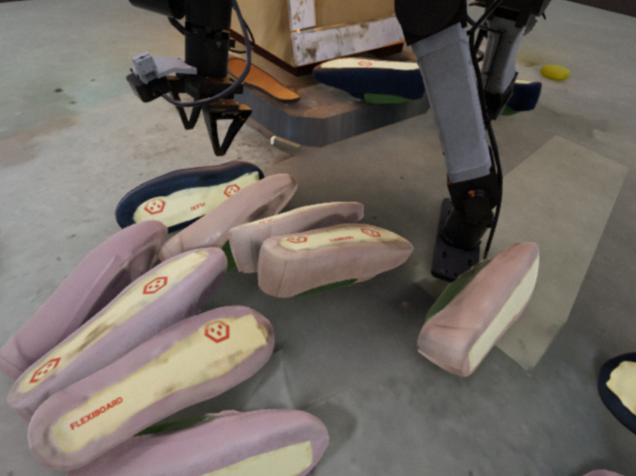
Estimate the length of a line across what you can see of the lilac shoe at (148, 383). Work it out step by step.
Physical size ≈ 7.1 cm
Edges: (131, 351), (166, 417)
Apparent size = √((166 - 131)² + (417 - 351)²) = 75 px
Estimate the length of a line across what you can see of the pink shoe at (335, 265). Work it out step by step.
Physical size ≈ 8.8 cm
Edges: (328, 227), (340, 288)
Apparent size = √((340 - 328)² + (288 - 227)²) = 62 px
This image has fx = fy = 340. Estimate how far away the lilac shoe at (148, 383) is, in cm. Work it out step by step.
Depth = focal length · physical size / apparent size = 340 · 7.1 / 75 = 32.2 cm
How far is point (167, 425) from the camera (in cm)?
34.2
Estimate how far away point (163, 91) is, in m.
0.422
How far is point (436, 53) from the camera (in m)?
0.380
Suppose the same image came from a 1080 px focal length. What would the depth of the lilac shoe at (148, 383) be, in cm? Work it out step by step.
Depth = focal length · physical size / apparent size = 1080 · 7.1 / 75 = 102.2 cm
